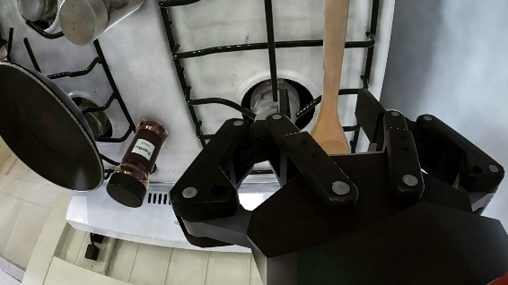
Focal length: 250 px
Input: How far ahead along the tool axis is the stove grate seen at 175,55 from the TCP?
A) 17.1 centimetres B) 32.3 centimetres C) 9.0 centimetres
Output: C)
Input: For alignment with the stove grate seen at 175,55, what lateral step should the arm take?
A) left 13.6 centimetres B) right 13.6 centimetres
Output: A)
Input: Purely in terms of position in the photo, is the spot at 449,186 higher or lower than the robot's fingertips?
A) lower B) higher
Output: A)
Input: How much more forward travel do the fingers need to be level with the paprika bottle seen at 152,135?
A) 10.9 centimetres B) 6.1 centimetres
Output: A)
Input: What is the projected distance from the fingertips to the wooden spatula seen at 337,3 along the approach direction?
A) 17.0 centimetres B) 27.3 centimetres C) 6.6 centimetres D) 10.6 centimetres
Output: C)
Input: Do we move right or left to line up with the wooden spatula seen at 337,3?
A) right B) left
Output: A)
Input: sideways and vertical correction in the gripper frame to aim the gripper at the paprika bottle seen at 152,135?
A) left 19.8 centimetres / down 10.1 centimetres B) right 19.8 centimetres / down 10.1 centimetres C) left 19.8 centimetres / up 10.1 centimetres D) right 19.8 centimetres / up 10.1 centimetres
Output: A)
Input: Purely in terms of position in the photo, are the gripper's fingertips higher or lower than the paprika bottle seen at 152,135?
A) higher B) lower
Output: A)
